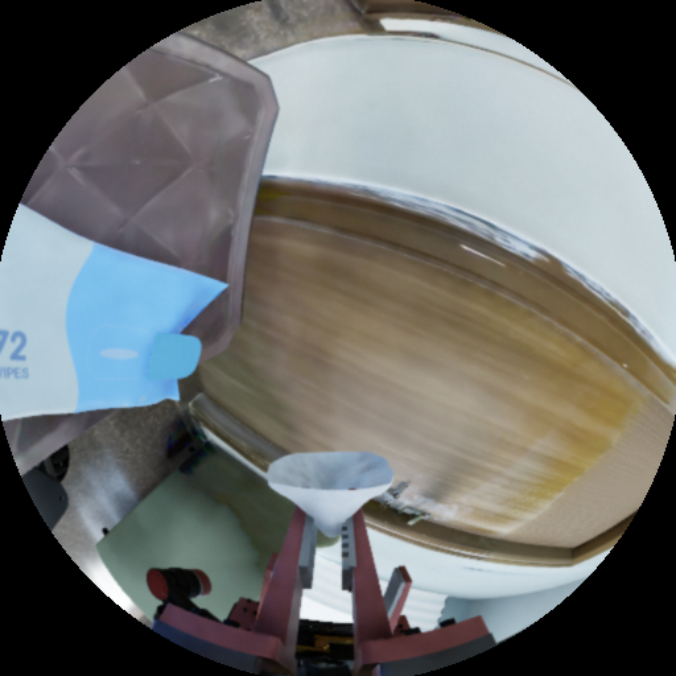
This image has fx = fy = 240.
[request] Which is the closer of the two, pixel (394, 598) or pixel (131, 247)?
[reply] Pixel (394, 598)
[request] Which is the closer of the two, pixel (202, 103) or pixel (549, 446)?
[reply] Pixel (202, 103)
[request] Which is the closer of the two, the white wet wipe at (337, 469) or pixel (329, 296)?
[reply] The white wet wipe at (337, 469)
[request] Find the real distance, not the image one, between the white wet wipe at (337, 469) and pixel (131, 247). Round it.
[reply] 8 inches
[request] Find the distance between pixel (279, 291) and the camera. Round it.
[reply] 19 inches
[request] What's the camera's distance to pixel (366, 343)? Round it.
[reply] 18 inches
